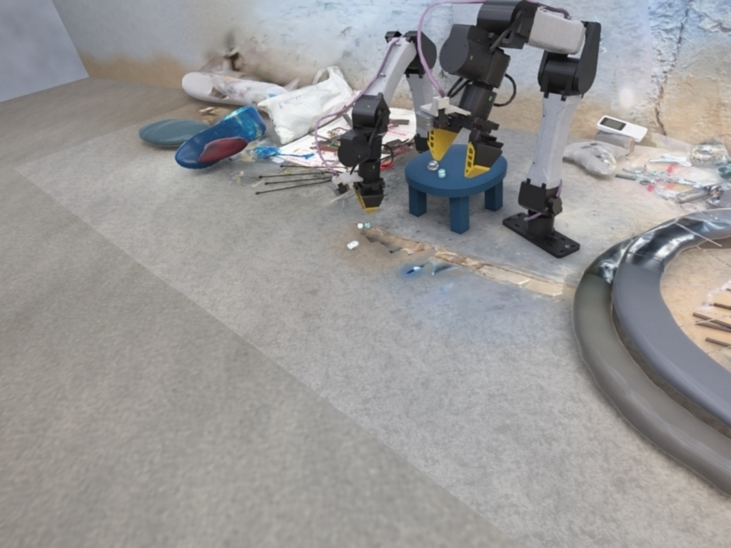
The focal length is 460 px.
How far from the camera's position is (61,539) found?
687mm

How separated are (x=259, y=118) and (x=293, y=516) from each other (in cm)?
168.9

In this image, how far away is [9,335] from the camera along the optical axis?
1116 millimetres

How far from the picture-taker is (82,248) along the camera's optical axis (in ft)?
4.65

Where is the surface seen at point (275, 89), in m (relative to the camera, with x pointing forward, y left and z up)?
(2.201, 0.425, 0.876)

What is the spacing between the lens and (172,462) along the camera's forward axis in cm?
76.6

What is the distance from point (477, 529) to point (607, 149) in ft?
3.82

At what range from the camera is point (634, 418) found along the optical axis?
2.273 feet

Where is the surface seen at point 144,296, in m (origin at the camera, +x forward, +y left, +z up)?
(1.173, 0.559, -0.057)

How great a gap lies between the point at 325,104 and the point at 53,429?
1.56m

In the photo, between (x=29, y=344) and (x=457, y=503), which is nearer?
(x=457, y=503)

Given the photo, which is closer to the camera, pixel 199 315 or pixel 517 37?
pixel 517 37

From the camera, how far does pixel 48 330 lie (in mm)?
1112

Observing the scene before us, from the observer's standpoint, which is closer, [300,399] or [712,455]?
[712,455]

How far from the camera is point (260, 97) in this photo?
214.9 cm

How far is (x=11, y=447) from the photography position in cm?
83.4

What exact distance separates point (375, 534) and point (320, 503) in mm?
92
